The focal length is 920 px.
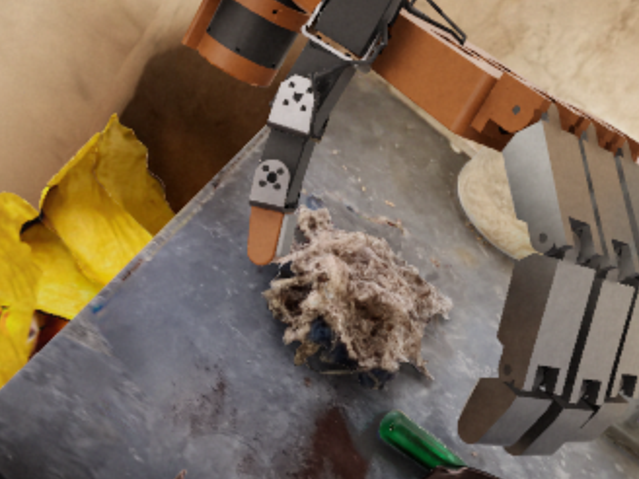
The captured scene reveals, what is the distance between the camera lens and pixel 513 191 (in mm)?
447

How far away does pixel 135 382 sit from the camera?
0.60m

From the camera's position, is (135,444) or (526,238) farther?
(526,238)

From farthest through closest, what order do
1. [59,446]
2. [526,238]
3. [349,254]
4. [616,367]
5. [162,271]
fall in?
[526,238]
[349,254]
[162,271]
[59,446]
[616,367]

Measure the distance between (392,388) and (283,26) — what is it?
0.29 meters

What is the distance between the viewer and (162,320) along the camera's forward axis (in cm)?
64.5

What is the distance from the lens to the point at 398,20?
20.34 inches

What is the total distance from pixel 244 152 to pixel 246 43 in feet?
0.50

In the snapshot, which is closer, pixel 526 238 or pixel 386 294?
pixel 386 294

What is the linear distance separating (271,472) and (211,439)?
0.05 meters

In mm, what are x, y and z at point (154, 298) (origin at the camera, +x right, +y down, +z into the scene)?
(-114, 41, 653)

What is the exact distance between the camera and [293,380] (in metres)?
0.68

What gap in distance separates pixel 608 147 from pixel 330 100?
0.508 feet

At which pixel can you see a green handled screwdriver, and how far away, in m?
[419, 441], 0.679 m

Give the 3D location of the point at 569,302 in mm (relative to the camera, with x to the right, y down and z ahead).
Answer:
(117, 29, 433)

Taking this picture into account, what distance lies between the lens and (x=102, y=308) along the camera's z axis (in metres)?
0.62

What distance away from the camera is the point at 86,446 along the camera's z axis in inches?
21.64

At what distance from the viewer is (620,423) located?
845 mm
